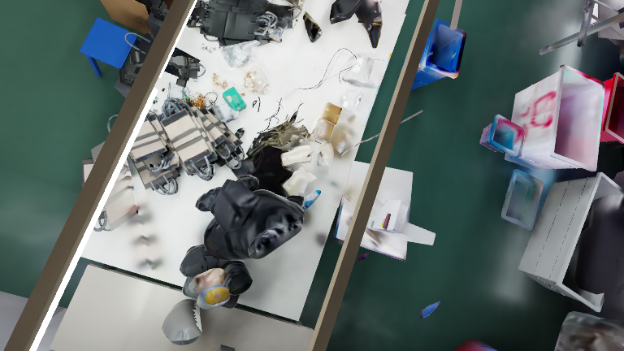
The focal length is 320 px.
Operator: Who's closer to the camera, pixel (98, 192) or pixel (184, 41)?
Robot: Pixel (98, 192) is closest.
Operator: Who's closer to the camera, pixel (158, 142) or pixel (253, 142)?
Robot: Pixel (158, 142) is closest.
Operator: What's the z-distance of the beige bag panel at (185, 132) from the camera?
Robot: Close to 2.11 meters.
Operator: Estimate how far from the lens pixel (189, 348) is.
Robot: Roughly 2.18 meters.
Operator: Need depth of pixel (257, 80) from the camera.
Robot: Around 2.35 meters.
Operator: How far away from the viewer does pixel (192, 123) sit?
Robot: It's 2.12 meters away.
